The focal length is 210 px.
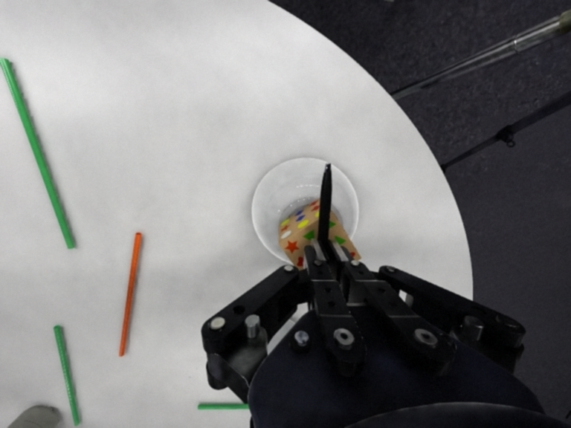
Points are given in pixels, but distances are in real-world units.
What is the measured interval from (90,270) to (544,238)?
1.922 meters

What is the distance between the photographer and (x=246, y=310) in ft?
0.285

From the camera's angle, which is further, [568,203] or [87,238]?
[568,203]

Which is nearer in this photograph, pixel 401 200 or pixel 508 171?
pixel 401 200

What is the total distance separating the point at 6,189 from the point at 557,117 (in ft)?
6.066

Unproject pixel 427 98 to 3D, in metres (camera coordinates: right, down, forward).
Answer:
(0.643, -0.525, 0.933)

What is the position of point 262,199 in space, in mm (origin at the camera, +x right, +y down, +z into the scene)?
(-29, -18, 252)

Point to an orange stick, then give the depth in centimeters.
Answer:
[134, 261], 32.0 centimeters

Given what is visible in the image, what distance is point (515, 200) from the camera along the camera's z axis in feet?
3.520

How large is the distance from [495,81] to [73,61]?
142.9 cm

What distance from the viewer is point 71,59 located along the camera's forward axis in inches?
9.92

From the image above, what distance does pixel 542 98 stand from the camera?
0.939 metres

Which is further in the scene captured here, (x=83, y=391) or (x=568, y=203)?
(x=568, y=203)

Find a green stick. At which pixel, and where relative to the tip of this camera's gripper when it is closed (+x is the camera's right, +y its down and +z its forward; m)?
[62,354], offset (-0.432, 0.224, 0.204)

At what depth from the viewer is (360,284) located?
0.100 m

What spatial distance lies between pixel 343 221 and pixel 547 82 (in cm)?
143.4

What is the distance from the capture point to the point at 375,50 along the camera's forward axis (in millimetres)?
879

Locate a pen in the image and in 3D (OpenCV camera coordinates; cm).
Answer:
(323, 236), at (2.9, 1.7, 15.8)

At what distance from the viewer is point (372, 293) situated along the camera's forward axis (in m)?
0.089

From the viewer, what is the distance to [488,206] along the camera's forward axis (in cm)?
107.9
